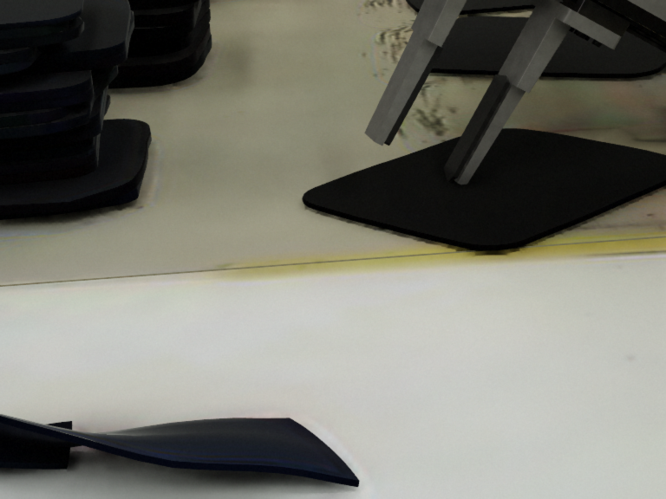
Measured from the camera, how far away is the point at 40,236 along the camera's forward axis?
84.1cm

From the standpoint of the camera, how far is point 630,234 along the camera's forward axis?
0.806m

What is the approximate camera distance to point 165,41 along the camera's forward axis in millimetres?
1057

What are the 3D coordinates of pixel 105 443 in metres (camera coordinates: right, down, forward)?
(-0.065, 0.056, 0.606)

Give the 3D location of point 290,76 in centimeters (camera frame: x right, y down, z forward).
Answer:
(-2.1, -8.6, 105.6)

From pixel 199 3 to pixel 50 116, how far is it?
257 millimetres

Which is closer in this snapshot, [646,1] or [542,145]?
[646,1]

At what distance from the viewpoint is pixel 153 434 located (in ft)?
2.058

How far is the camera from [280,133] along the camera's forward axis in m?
0.960

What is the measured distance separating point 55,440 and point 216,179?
0.937 ft

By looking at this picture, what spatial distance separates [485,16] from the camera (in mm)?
1141

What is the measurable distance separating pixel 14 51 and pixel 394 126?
0.155 metres

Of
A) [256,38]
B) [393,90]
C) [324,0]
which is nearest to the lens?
[393,90]

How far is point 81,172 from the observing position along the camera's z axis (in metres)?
0.878

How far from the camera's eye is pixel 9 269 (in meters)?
0.805

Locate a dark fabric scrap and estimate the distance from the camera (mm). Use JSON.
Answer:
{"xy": [304, 455], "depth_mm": 620}

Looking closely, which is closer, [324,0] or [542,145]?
[542,145]

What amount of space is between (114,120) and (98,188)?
10.1 centimetres
